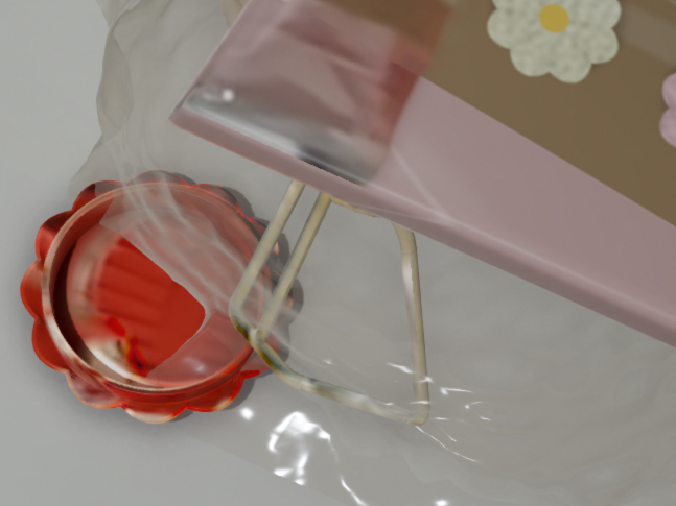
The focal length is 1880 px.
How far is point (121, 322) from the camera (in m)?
0.591
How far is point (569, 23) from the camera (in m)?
0.479
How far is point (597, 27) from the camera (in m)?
0.479
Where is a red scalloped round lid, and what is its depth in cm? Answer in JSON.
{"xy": [102, 278], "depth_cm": 59.6}
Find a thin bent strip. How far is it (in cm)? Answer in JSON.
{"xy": [266, 355], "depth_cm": 56.7}
